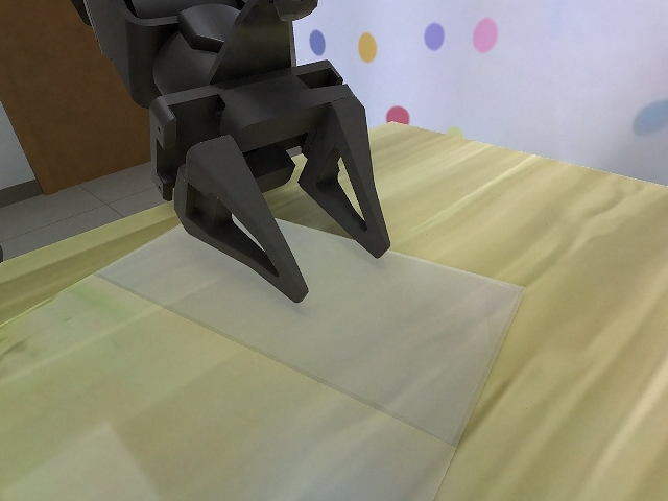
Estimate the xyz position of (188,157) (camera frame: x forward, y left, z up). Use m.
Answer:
(0.186, 0.061, 0.039)

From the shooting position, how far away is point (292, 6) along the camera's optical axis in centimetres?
16.3

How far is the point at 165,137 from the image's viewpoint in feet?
0.639

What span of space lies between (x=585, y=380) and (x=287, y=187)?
0.235 meters

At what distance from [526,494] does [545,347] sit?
0.068 meters

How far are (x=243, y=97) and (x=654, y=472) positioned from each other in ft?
0.693

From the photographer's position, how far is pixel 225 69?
0.201 m

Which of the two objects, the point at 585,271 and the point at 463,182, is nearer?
the point at 585,271

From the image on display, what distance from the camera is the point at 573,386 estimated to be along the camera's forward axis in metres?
0.169

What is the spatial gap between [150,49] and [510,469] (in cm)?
24.3

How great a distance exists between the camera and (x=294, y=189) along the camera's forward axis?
1.097 ft

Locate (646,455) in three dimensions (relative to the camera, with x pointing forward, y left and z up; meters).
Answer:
(0.145, -0.102, -0.067)

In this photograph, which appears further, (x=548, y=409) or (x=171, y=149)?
(x=171, y=149)

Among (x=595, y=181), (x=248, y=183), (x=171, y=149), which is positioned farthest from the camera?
(x=595, y=181)

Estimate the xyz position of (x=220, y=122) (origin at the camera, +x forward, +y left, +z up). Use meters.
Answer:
(0.209, 0.053, 0.060)

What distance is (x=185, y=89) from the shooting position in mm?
221

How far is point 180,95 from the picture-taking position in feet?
0.639

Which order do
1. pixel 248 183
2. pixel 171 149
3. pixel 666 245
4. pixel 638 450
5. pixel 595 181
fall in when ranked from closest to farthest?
pixel 638 450 → pixel 248 183 → pixel 171 149 → pixel 666 245 → pixel 595 181

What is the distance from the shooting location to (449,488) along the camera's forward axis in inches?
5.48

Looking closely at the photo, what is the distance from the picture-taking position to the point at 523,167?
344 mm

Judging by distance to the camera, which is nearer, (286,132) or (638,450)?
(638,450)

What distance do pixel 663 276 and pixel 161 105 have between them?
0.252 metres

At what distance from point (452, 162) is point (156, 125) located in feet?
0.791
